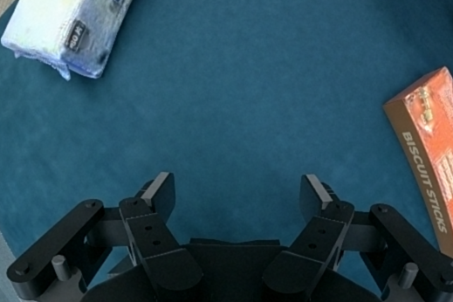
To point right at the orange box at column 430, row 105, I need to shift 20.3 centimetres to the right and 4.1 centimetres up.
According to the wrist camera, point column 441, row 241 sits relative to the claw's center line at 13.0 centimetres down.
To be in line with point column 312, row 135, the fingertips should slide 7.7 centimetres to the right.
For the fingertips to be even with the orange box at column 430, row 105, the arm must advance 8.7 centimetres.
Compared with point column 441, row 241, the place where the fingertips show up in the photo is higher.
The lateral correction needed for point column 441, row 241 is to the right.
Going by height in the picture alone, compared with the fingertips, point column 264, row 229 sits lower.
